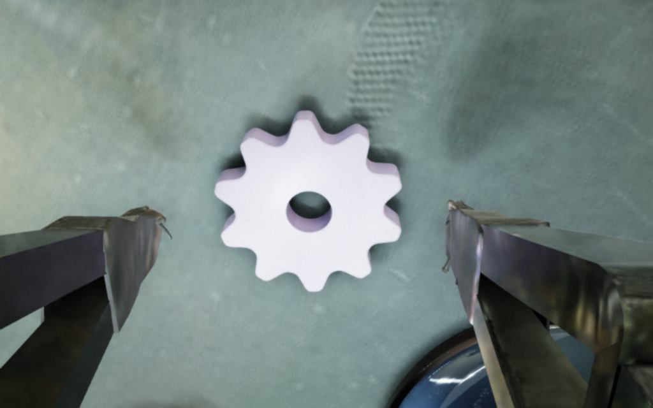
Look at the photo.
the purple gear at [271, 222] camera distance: 15.9 cm
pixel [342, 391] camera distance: 19.8 cm
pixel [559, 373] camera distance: 10.0 cm
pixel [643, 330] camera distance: 6.1 cm
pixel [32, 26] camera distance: 14.5 cm
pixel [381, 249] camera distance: 17.2 cm
